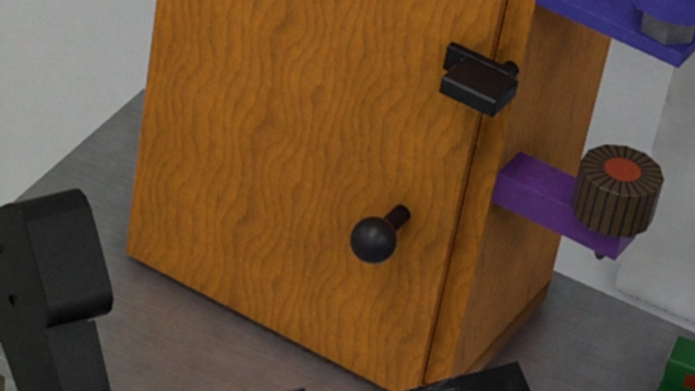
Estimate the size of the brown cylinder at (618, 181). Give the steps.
Actual span ≈ 4.7 cm
Edge pixels: (604, 235), (628, 146)
Apparent span = √((628 - 604)² + (235 - 146)²) = 92 px
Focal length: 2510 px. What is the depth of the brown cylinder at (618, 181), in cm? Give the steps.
Depth = focal length · actual span / apparent span = 2510 · 4.7 / 92 = 128.2 cm
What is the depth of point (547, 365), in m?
1.376
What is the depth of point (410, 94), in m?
1.227
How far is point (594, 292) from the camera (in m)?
1.434
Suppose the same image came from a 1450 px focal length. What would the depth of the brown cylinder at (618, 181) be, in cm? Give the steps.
Depth = focal length · actual span / apparent span = 1450 · 4.7 / 92 = 74.1 cm
